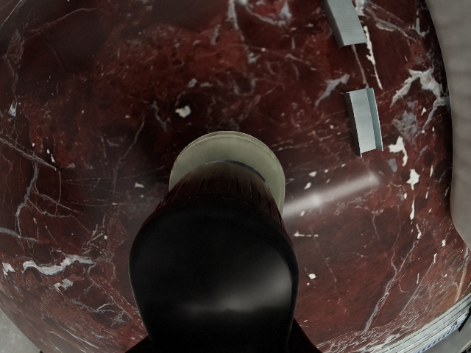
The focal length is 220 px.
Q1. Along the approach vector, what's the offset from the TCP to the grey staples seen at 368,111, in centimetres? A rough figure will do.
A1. 3 cm.

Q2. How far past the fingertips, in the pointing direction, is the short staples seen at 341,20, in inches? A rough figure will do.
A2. 1 in.

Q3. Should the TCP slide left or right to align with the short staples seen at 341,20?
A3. Right.

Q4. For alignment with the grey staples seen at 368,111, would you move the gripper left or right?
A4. Right.

